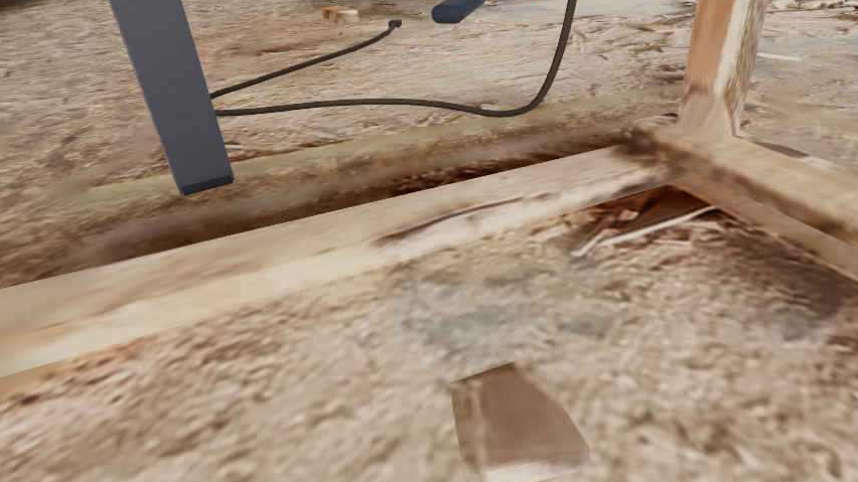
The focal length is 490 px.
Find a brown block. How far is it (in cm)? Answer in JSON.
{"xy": [527, 424], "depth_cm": 19.9}
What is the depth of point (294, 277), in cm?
29.1
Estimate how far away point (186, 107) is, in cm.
38.9
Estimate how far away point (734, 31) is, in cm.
34.7
